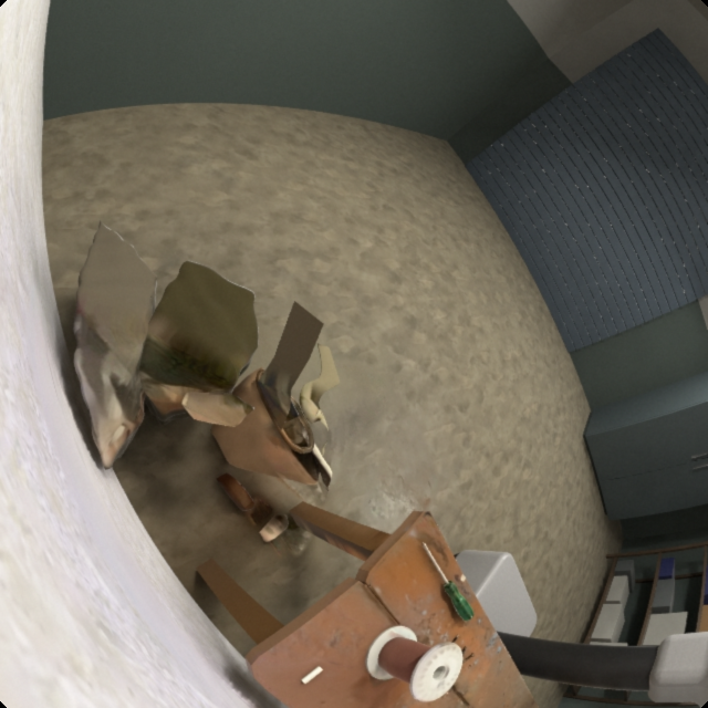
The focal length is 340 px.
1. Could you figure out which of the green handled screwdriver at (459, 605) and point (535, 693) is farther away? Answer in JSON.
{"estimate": "point (535, 693)"}
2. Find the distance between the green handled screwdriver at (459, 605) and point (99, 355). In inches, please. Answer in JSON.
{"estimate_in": 27.6}
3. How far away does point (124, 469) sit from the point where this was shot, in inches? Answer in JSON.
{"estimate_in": 26.1}
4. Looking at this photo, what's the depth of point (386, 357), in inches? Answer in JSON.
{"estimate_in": 49.4}
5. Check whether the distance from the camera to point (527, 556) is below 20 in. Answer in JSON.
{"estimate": false}
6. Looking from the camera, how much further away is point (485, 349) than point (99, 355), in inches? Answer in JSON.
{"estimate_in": 49.2}
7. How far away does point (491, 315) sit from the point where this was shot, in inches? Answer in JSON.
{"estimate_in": 71.8}
